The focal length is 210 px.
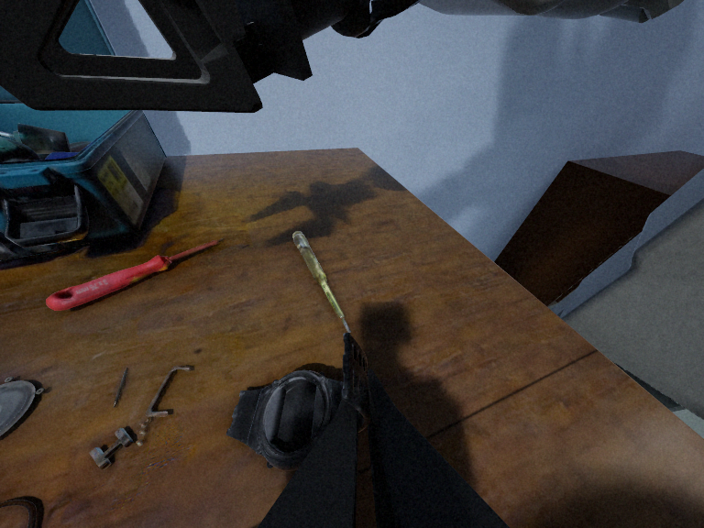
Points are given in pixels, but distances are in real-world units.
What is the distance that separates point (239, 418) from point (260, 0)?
21.2cm

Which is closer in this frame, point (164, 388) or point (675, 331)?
point (164, 388)

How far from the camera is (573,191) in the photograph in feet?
3.36

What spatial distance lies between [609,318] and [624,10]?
42.1 cm

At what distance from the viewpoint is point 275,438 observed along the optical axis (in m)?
0.12

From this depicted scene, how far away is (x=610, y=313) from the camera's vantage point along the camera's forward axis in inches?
9.89

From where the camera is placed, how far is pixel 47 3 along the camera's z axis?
64mm

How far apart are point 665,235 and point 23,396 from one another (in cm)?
52.6

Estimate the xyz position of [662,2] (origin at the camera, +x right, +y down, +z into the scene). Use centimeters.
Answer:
(38.6, -32.6, 26.2)

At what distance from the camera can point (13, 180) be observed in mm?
172

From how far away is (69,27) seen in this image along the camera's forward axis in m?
0.31

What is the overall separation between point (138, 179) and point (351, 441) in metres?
0.41

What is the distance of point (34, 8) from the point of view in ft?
0.21

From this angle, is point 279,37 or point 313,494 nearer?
point 313,494

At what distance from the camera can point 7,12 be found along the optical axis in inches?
2.45

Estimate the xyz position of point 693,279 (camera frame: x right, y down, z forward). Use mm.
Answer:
(318, 14, 196)

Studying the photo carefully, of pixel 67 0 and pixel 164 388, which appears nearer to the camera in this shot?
pixel 67 0
